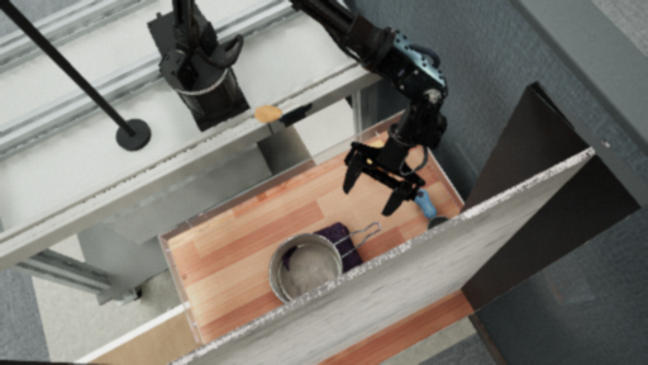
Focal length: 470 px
The range from the camera to the silver metal vessel seen at (x=322, y=266) is 64cm.
In this photo, of pixel (x=470, y=105) and pixel (x=546, y=190), the more distant one is pixel (x=470, y=105).
The vector from the silver metal vessel seen at (x=322, y=266) to pixel (x=48, y=9) has a length of 161cm.
The estimated depth of pixel (x=258, y=169) from the camera is 107cm.
Judging by eye, pixel (x=48, y=9) is 167cm from the camera.
In this image, the depth of pixel (x=152, y=79) is roughly 85cm.
